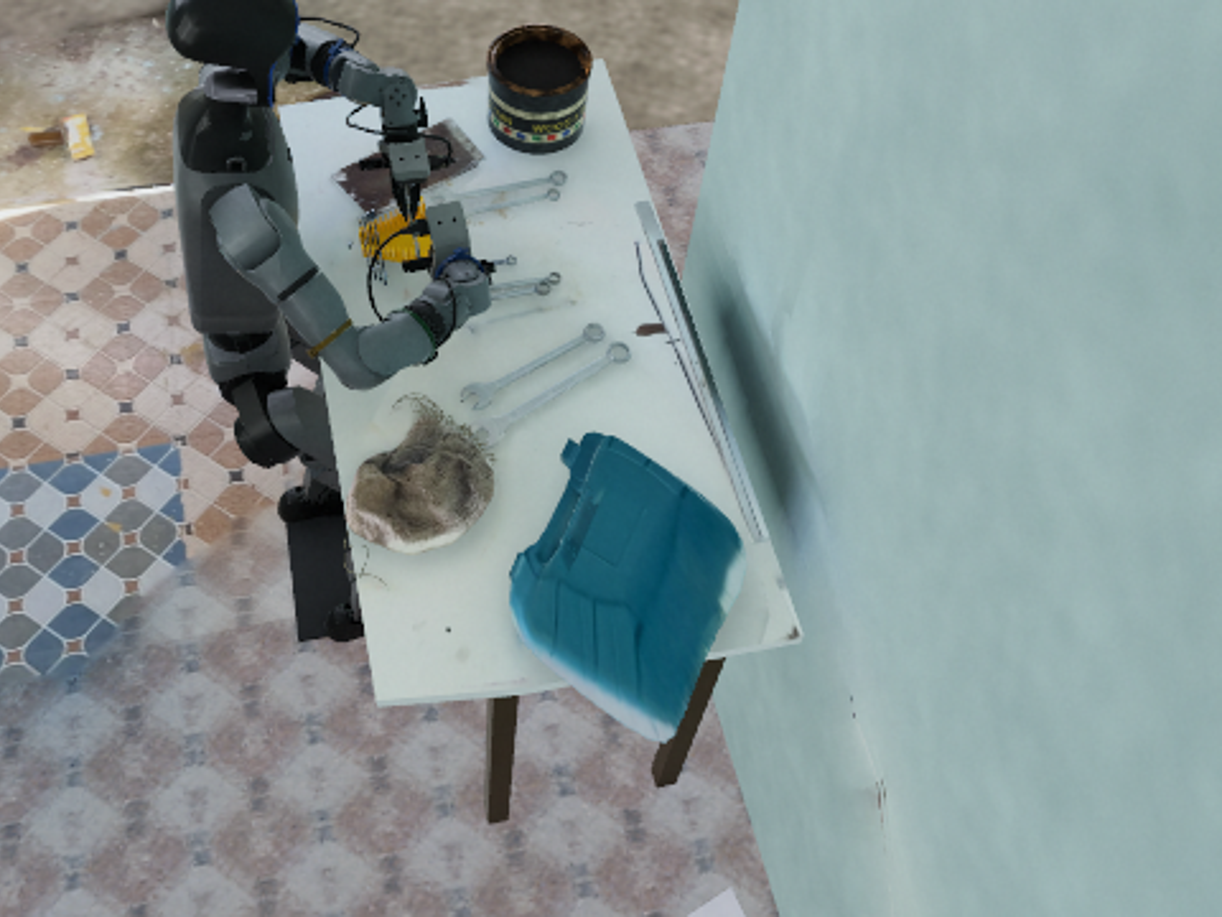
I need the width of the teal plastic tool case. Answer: 0.8 feet
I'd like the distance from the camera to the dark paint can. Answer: 6.2 feet
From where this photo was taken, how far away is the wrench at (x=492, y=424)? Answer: 5.7 feet
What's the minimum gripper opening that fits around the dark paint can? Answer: 0.5 feet
